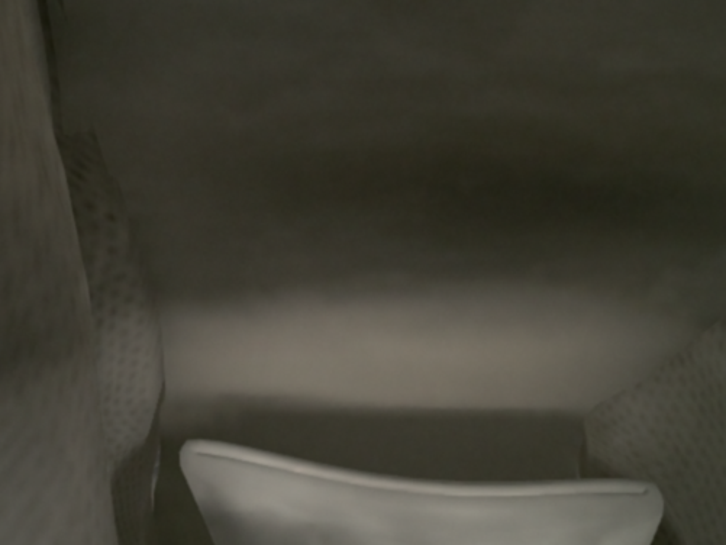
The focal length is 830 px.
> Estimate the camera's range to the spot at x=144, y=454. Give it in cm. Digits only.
12.8
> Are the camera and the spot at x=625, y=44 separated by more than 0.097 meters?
no
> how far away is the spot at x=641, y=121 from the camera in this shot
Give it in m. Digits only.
0.069
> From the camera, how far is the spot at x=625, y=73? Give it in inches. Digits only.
2.6
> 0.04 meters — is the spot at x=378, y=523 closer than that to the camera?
no
